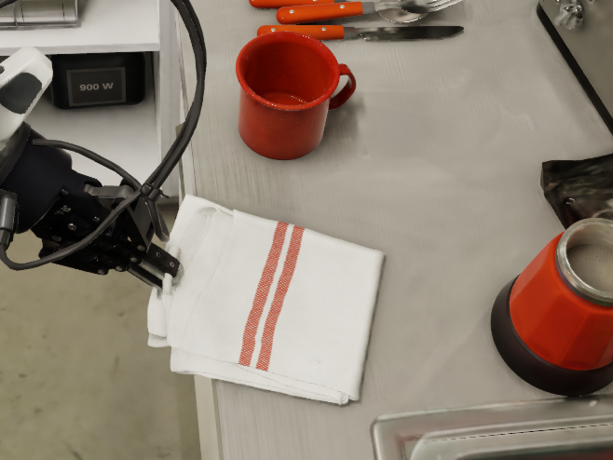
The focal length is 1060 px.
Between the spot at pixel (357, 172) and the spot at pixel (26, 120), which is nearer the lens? The spot at pixel (357, 172).
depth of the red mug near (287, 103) 99.6 centimetres.
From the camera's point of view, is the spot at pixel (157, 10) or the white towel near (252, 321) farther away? The spot at pixel (157, 10).
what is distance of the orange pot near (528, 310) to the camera 83.5 centimetres.
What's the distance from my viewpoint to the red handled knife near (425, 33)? 106.7 centimetres.
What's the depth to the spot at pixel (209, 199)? 93.1 centimetres.
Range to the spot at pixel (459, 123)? 101.2 centimetres.
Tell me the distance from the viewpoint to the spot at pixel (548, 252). 81.3 centimetres.
